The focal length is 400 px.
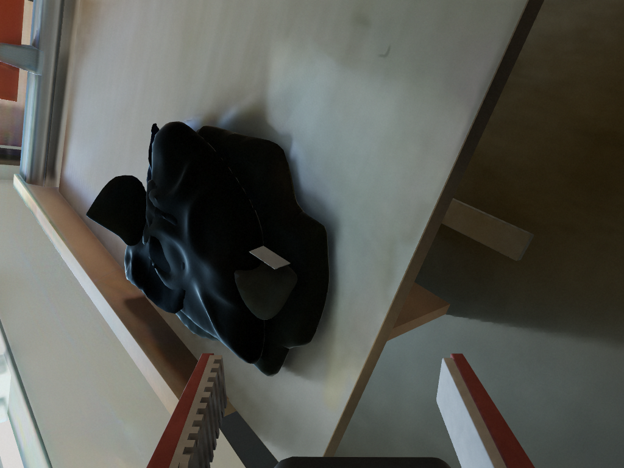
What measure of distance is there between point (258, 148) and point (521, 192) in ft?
2.498

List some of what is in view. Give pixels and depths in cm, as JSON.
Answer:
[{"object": "crumpled black cloth", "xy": [120, 212], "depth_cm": 52.7}]

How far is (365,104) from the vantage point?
382 millimetres

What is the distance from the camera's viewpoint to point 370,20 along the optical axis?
375 millimetres

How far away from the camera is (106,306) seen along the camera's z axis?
658 mm

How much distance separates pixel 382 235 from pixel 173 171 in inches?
10.51

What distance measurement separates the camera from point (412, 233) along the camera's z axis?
1.163ft

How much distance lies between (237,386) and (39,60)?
83.4cm

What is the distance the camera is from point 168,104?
0.623 meters

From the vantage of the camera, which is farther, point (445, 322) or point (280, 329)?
point (445, 322)

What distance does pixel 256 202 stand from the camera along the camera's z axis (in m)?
0.449

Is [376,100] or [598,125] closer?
[376,100]

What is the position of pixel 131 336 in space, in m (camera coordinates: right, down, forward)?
(-0.269, 0.152, 0.601)

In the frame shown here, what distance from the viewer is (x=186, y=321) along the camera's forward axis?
22.01 inches

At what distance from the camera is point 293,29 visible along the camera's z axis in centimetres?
44.1

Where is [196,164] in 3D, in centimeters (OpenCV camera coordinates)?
(-13.2, -7.9, 46.0)

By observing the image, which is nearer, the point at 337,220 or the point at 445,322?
the point at 337,220

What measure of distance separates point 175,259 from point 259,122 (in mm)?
194
